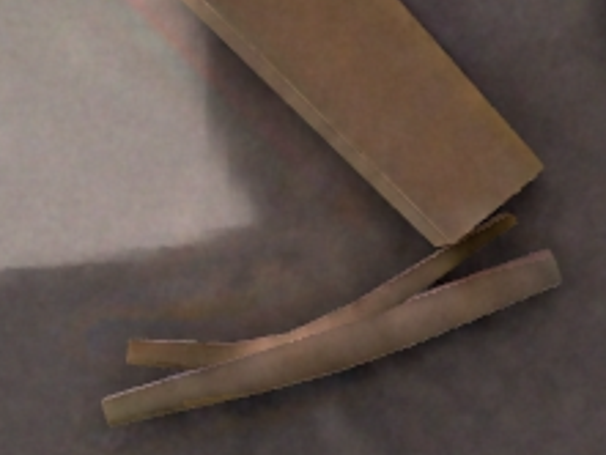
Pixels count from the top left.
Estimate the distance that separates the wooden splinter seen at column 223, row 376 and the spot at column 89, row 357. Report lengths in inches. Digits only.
1.1
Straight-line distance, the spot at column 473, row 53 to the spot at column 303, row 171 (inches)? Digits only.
1.7
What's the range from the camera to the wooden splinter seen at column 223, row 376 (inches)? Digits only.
5.7
